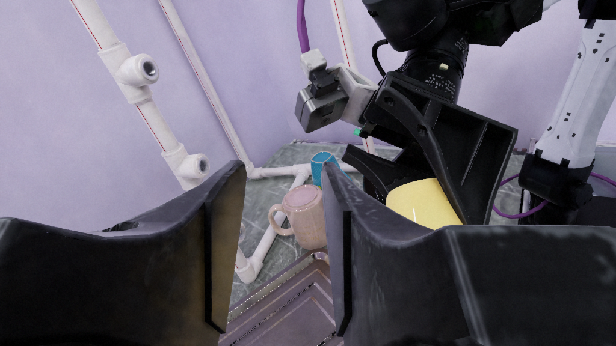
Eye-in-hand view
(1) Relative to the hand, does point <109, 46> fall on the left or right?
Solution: left
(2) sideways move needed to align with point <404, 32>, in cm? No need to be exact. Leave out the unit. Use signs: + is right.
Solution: +10
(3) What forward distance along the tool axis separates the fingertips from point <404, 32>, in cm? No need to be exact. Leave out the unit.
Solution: 17
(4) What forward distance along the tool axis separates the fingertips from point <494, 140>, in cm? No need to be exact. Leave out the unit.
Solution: 7
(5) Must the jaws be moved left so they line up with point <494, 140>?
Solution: no
